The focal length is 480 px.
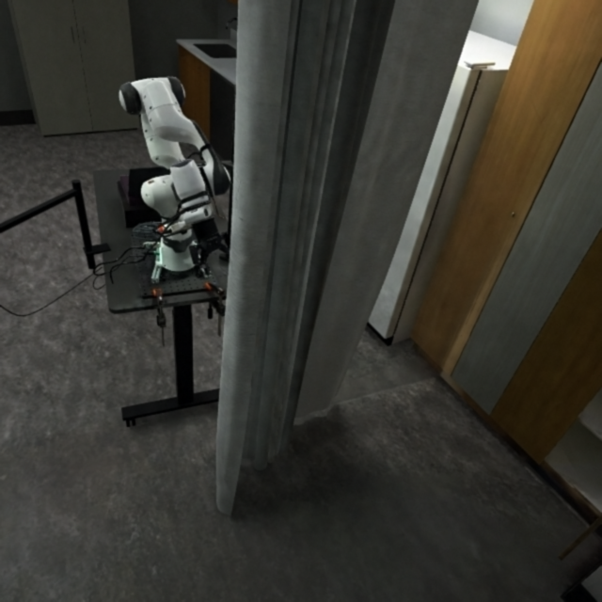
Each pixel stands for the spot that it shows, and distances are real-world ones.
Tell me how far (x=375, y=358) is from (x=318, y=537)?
1.196 meters

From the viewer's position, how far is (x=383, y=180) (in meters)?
1.687

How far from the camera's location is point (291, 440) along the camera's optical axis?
2480mm

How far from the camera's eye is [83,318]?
3.001 m

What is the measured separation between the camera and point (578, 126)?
185.7 centimetres

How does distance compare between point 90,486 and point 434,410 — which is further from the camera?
point 434,410

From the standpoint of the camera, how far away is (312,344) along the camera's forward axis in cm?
216.8

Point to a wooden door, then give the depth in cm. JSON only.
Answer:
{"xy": [525, 134], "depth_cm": 204.9}

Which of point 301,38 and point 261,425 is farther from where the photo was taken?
point 261,425

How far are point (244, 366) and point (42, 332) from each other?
6.030ft

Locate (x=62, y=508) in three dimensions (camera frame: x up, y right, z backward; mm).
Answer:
(-895, -1029, -2081)

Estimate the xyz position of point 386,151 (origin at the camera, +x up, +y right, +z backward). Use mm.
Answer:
(497, 284, -1608)

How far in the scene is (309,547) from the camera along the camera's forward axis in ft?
6.792

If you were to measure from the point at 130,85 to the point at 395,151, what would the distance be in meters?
0.908

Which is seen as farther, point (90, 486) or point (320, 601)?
point (90, 486)

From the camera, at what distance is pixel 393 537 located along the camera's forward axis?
2.147 metres

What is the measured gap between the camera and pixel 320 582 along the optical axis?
196.7cm

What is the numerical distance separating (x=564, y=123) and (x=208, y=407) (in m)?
2.104

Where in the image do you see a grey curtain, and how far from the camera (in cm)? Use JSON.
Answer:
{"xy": [305, 87], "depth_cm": 116.9}
